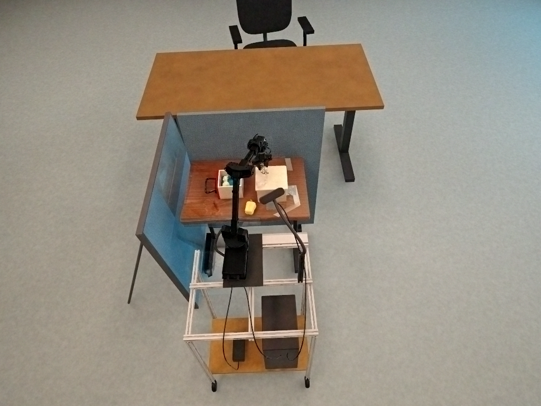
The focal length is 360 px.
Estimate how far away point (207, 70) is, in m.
2.488
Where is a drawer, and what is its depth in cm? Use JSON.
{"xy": [221, 191], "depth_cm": 172.7}
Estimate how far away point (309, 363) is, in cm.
164.2
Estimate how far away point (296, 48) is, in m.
2.634
